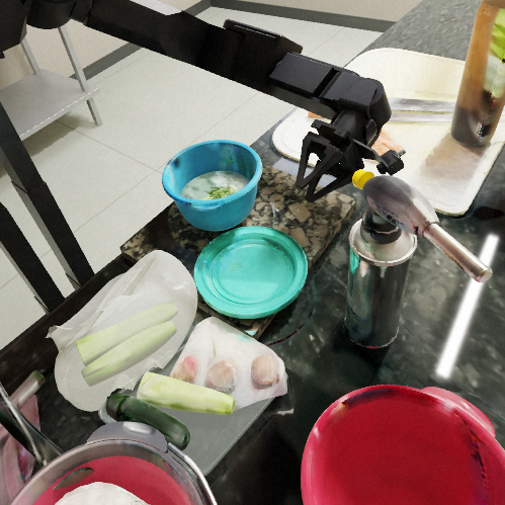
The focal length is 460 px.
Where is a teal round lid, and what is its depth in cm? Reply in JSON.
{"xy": [261, 269], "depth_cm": 71.4}
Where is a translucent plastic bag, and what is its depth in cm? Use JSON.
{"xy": [113, 337], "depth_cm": 59.5}
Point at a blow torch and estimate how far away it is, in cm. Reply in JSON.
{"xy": [387, 270], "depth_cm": 51.6}
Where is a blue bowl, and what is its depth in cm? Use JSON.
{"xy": [193, 158], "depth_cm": 83.9}
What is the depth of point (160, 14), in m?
0.797
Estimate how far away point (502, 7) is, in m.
0.719
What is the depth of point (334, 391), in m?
0.588
